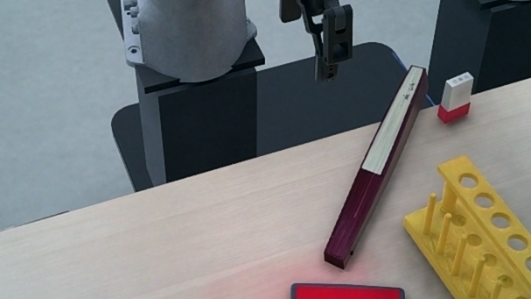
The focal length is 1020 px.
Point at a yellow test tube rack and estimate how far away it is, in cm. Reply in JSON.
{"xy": [491, 289], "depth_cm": 112.8}
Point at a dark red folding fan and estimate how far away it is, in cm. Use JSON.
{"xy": [378, 179], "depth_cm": 123.3}
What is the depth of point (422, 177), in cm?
126.0
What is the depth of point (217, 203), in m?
1.234
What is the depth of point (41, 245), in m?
1.193
